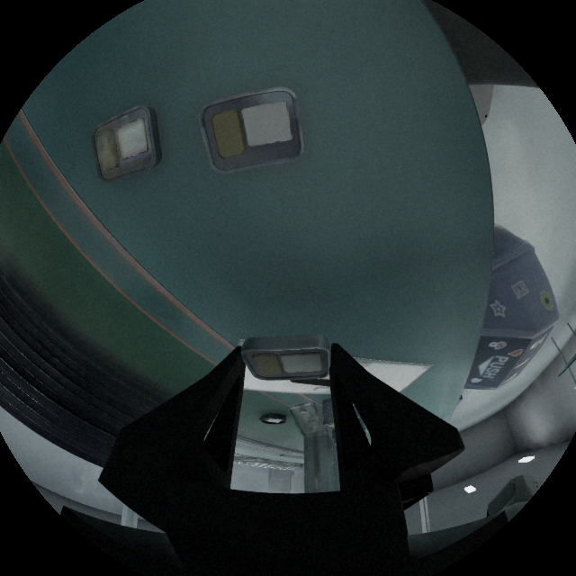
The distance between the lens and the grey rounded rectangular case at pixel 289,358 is 10 cm.
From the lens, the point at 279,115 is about 7 cm away.
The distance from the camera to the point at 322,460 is 24 cm.
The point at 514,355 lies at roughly 29 cm from the camera.
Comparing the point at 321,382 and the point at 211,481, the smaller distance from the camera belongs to the point at 211,481.
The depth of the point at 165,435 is 4 cm.
